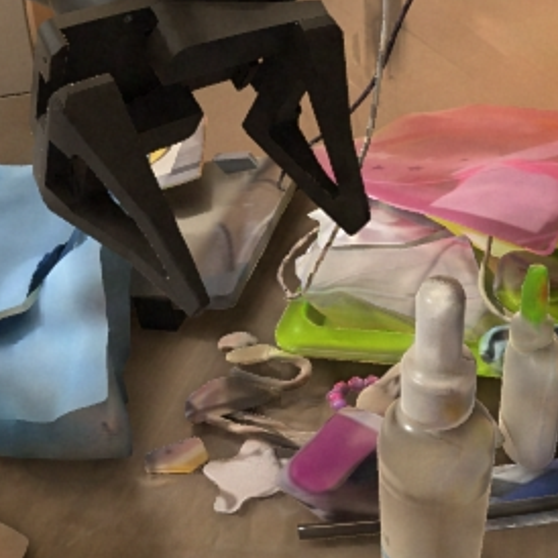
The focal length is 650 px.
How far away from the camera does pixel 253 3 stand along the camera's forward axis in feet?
0.74

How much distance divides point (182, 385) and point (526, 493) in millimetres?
214

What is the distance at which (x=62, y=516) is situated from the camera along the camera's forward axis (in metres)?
0.32

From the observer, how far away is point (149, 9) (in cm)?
20.5

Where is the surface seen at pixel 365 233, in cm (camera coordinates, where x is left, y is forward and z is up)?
(-5.7, 42.4, 3.0)

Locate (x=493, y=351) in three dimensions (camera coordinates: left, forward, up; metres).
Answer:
(-0.113, 0.326, -0.039)

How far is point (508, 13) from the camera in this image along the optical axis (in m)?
1.43

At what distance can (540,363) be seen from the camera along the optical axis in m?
0.27

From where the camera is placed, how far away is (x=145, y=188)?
0.19 metres

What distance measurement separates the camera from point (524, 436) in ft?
0.94

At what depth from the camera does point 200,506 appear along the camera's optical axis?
0.31 m
